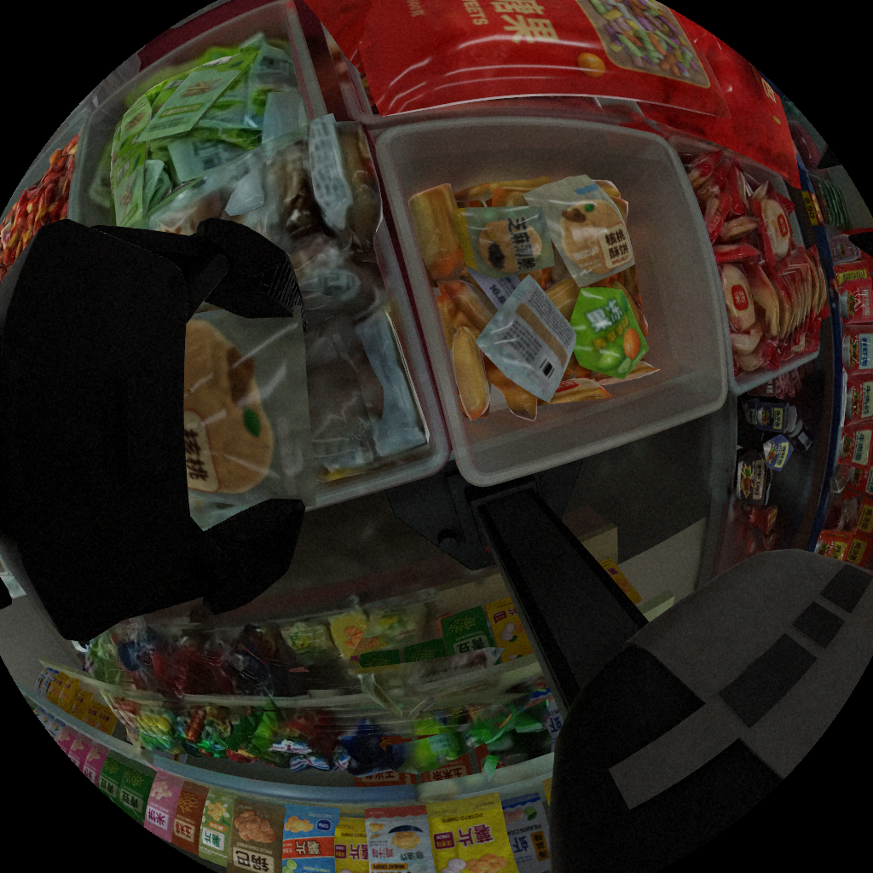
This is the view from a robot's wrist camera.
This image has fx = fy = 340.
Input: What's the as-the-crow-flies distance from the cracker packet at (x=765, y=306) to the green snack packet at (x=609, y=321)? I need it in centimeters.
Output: Just about 20.6 centimeters.
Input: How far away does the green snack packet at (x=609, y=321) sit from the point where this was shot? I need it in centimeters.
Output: It's about 30.3 centimeters away.
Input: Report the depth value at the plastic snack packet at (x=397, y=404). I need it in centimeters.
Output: Depth: 22.5 centimeters.
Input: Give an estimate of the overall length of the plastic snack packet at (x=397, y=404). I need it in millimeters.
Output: Somewhere around 114 millimeters.
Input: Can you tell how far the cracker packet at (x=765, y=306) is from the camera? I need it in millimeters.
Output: Maybe 228 millimeters.
